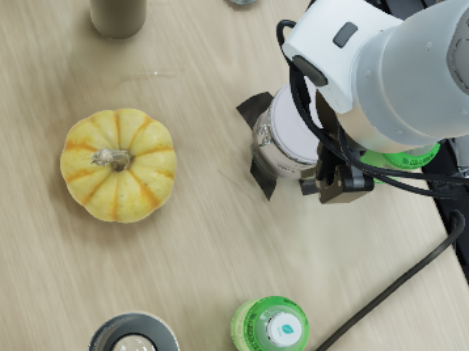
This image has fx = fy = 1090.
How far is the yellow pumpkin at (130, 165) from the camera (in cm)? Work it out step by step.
True size ≈ 12.7 cm
Edge pixels: (60, 165), (176, 165)
Size in the image = 176 − 60 = 116 px
Distance = focal length × true size / size in the image = 1090 × 12.7 / 116 = 119.3 cm
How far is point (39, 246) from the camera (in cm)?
121.5
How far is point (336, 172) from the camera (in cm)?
88.3
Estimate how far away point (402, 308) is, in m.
1.234
